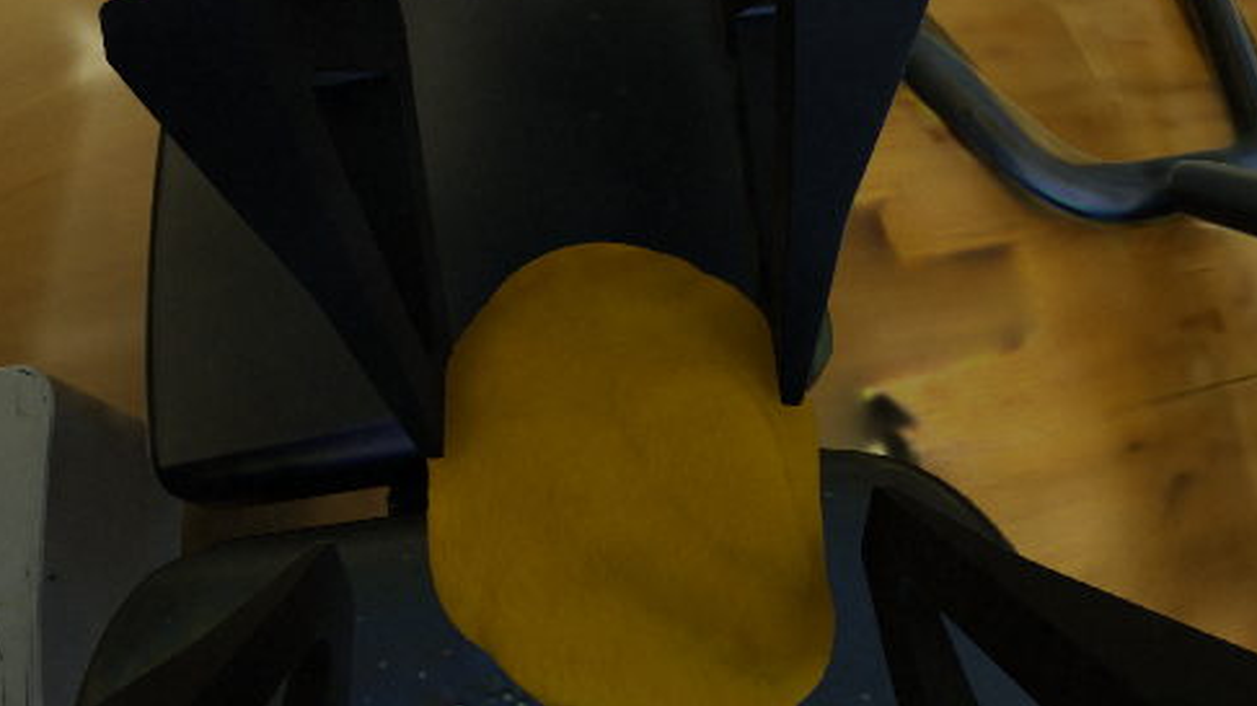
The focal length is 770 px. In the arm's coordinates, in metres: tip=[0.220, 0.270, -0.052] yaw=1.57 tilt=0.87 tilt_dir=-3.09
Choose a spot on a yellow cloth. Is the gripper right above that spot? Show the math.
Yellow cloth: at (588, 386)
Spot straight below the gripper: (608, 559)
Error right in the image ≈ 0.000 m
Error up in the image ≈ 0.024 m
Image right, in the arm's axes = (cos(yaw), sin(yaw)) = (cos(1.57), sin(1.57)) = (0.001, 1.000)
Image up, in the arm's axes = (-sin(yaw), cos(yaw)) = (-1.000, 0.001)
Move = error right · image right + error up · image up = 0.000 · (0.001, 1.000) + 0.024 · (-1.000, 0.001) = (-0.024, 0.000) m
New position = tip + move = (0.220, 0.270) + (-0.024, 0.000) = (0.196, 0.270) m
Distance to move = √((-0.024)² + 0.000²) = 0.024 m
Lined up (within 0.02 m)? 0.024 ≥ 0.02, so no
